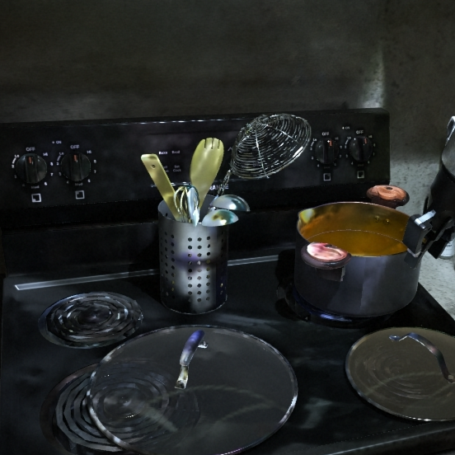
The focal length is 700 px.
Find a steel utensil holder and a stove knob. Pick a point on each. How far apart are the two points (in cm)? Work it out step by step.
Steel utensil holder: at (187, 303), depth ≈ 121.9 cm
Stove knob: at (26, 171), depth ≈ 120.0 cm
Offset in the image plane ≈ 35.4 cm
Depth offset = 121.9 - 120.0 = 1.9 cm
Total distance = √(offset in the image plane² + depth offset²) = √(35.4² + 1.9²) = 35.5 cm
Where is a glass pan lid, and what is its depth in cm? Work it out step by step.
Location: (177, 382)
Edge pixels: (86, 393), (297, 393)
Apparent size = 297 - 86 = 211 px
Real size ≈ 30.6 cm
Depth = focal length · real size / apparent size = 700 · 30.6 / 211 = 101.5 cm
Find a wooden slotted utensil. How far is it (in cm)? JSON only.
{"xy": [202, 172], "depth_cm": 118.7}
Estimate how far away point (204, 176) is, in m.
1.195
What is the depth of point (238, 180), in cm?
133.9
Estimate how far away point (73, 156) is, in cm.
120.8
